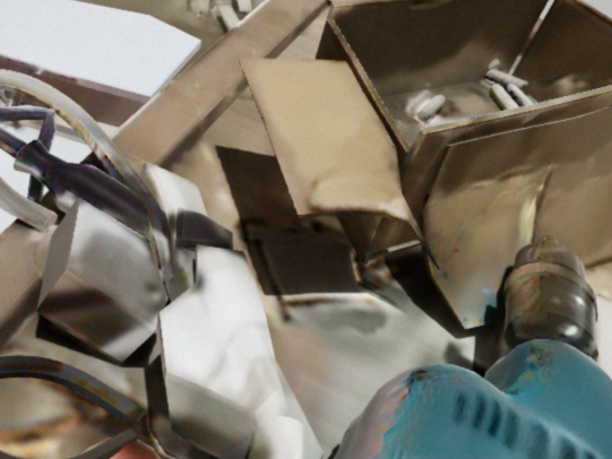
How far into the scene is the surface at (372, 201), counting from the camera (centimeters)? Roughly 25.7 cm.
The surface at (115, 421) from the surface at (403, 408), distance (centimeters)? Just about 10.0 cm.
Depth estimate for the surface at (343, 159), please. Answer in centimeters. About 26.2 cm from the camera.
